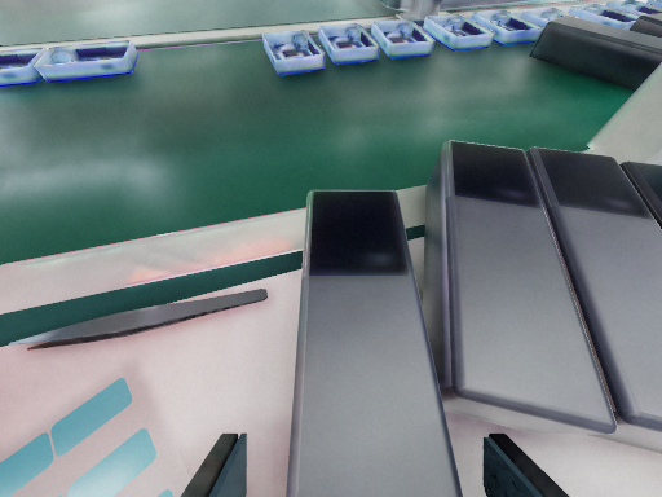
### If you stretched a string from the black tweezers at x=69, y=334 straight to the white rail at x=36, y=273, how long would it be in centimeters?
7.4cm

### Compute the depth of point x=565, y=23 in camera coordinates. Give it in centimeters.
36.4cm

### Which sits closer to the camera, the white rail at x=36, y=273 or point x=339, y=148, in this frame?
the white rail at x=36, y=273

